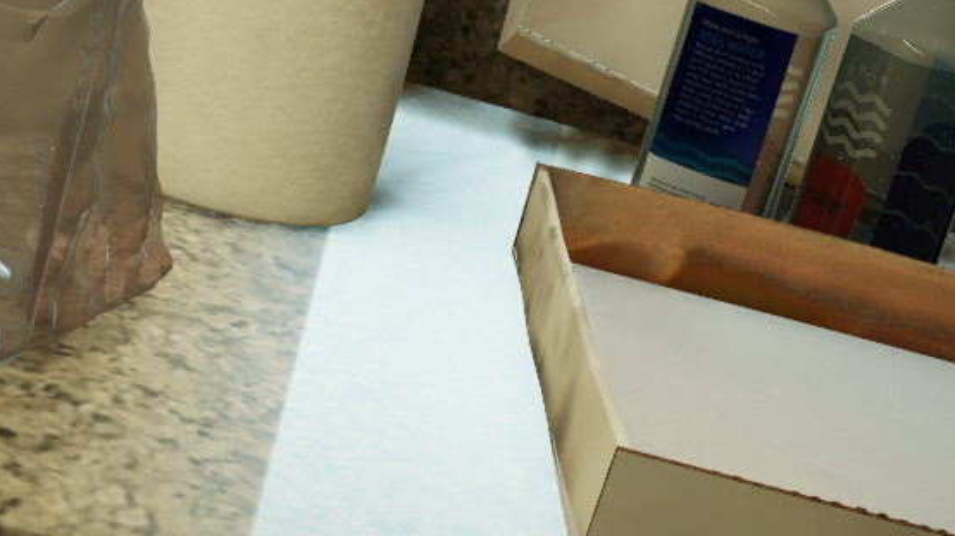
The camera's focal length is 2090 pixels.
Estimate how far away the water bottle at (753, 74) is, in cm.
94.6
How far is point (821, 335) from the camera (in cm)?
91.4
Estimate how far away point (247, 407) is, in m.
0.66
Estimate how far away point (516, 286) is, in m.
0.87
